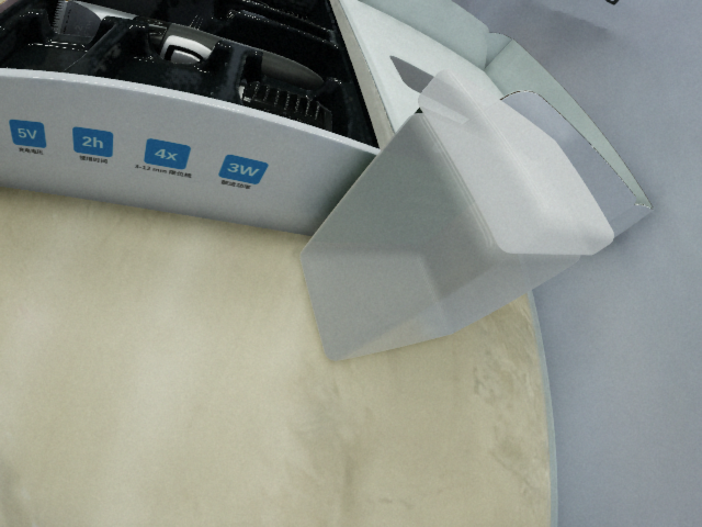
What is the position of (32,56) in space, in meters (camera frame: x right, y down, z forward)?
(-0.151, -0.098, 0.085)

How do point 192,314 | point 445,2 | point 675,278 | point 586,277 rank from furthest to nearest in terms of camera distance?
point 445,2 → point 586,277 → point 675,278 → point 192,314

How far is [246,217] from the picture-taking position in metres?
0.144

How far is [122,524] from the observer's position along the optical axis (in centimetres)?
6.6

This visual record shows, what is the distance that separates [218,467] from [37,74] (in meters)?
0.142

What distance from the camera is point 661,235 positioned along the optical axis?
191 mm

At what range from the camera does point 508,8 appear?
1.727 ft

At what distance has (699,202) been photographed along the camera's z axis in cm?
16.1

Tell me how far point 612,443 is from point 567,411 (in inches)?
2.05

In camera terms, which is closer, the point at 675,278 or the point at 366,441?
the point at 366,441

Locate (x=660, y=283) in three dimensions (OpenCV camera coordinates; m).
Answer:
(0.240, 0.016, 0.183)

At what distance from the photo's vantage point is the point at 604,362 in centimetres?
20.8

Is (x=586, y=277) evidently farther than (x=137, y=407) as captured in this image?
Yes

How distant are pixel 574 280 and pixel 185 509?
0.325m

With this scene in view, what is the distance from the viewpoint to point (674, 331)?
0.528ft

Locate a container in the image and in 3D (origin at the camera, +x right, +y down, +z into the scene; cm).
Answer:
(500, 149), at (3.4, -2.6, 6.9)

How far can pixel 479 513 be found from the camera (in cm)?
13.1

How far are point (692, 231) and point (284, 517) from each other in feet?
1.045
